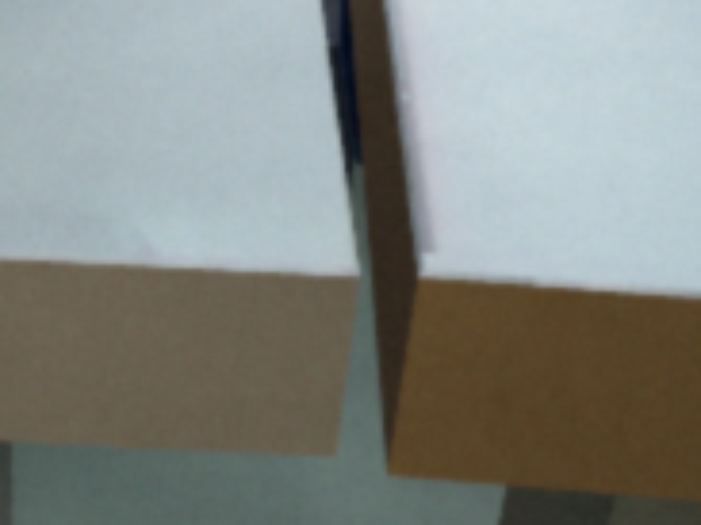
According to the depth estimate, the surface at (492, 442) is 24 cm from the camera.
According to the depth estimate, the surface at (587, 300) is 23 cm from the camera.
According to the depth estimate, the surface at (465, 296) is 23 cm from the camera.
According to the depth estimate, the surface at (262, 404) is 23 cm from the camera.
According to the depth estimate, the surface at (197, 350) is 23 cm from the camera.
